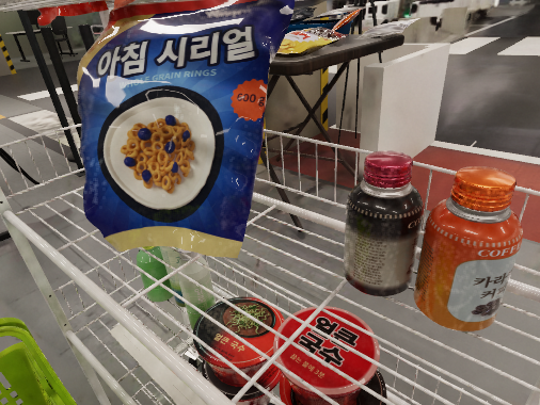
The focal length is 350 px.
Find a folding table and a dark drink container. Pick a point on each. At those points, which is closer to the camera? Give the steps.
Folding table: at (280, 67), depth ≈ 112.5 cm
Dark drink container: at (375, 265), depth ≈ 31.0 cm
Compare the depths: 31.0 < 112.5
Closer to the camera: dark drink container
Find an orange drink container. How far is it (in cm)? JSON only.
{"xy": [472, 294], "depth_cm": 26.6}
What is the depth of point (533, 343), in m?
1.00
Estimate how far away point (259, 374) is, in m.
0.28
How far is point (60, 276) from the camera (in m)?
1.43
